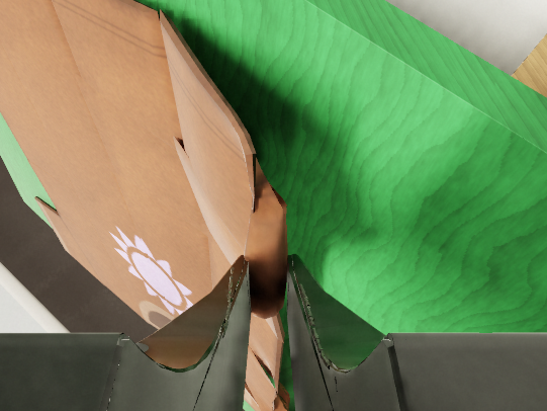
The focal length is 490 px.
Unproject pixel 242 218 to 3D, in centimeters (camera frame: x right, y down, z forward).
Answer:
(-1.1, 0.5, 17.6)

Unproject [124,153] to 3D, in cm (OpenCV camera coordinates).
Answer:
(-8.9, -3.1, 28.8)

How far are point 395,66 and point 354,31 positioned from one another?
1.5 centimetres

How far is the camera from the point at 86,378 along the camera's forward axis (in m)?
0.034

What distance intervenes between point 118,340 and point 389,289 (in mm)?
181

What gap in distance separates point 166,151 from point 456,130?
0.504ft

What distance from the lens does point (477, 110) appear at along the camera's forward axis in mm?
128

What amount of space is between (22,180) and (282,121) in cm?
46.8

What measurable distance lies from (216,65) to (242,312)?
10.6 centimetres

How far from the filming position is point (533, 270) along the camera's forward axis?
149mm

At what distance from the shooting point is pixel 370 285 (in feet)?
0.699

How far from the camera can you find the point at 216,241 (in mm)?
273

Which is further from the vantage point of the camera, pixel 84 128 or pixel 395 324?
pixel 84 128

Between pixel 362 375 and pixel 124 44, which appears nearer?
pixel 362 375

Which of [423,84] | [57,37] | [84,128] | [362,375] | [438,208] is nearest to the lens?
[362,375]

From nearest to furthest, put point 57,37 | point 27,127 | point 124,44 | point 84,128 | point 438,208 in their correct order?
point 438,208 < point 124,44 < point 57,37 < point 84,128 < point 27,127

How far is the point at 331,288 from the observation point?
23.7cm

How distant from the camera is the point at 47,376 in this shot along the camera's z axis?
0.113 ft

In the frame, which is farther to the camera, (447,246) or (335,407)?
(447,246)

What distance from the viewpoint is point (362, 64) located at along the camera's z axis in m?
0.143

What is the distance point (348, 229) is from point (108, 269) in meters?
0.389

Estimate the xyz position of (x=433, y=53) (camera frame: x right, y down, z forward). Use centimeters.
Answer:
(4.5, -4.3, 13.8)

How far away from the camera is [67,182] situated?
1.359 feet
